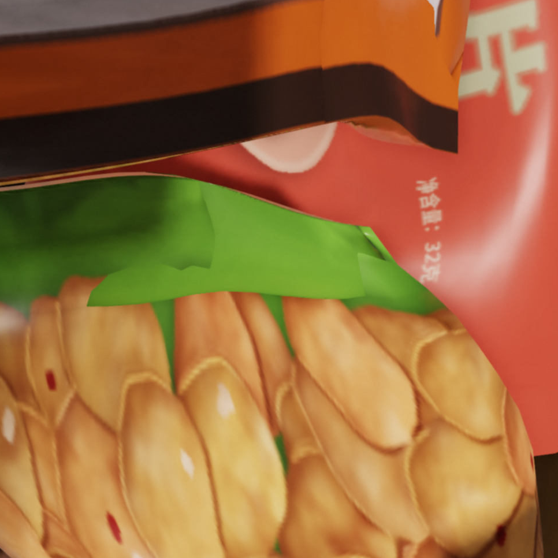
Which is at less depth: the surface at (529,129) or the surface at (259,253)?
The surface at (259,253), I think.

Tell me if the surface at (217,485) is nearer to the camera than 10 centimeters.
Yes

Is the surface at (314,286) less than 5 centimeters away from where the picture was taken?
No

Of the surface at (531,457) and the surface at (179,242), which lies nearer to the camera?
the surface at (179,242)

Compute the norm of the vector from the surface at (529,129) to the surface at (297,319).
Around 4.5 centimeters.

